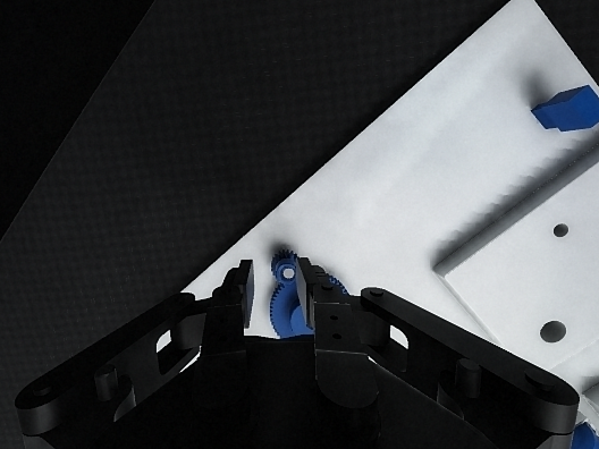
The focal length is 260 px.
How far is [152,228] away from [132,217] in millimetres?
18

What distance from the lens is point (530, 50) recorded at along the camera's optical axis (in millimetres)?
190

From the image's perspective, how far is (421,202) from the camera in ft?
0.67

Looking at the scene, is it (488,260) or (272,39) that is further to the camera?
(488,260)

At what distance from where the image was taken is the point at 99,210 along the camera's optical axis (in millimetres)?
179

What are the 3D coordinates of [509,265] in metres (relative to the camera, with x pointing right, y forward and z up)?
(0.135, 0.206, -0.026)

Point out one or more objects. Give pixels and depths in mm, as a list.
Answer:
- blue block (585, 113): 176 mm

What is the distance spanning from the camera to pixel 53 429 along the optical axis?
5.6 cm

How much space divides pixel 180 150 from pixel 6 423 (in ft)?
1.02

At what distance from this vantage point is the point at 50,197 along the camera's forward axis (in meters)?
0.17

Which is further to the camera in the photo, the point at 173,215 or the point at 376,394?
the point at 173,215

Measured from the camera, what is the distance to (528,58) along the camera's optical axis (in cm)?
19.1

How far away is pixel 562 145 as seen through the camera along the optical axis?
206mm

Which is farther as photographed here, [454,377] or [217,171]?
[217,171]

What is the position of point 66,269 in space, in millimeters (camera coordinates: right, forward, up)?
(-196, 185, -36)

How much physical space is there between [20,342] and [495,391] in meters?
0.32

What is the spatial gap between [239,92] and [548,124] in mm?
205

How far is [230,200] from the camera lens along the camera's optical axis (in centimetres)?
19.3
